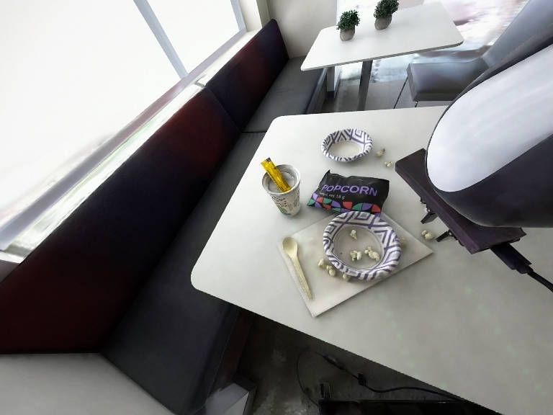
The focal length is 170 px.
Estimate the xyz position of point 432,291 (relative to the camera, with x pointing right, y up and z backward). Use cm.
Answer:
(29.1, -15.7, -31.9)

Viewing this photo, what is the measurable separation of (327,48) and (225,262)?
1437 mm

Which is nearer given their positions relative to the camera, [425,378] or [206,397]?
[425,378]

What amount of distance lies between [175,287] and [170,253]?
0.177m

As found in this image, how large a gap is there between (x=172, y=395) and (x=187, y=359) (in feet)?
0.292

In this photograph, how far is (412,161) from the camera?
229 mm

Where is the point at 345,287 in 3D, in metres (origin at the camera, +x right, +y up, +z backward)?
(0.142, -0.165, -0.353)

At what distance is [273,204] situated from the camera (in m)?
0.521

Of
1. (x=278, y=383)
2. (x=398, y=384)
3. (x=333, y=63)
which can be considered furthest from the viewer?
(x=333, y=63)

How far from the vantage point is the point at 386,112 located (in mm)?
633

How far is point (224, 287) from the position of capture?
0.416 meters

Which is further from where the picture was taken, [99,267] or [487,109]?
[99,267]

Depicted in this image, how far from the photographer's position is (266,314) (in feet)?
1.189

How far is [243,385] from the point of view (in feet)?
2.619

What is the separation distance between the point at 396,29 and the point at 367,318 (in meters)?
1.563

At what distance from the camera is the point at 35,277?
0.537 metres

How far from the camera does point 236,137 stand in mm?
1246
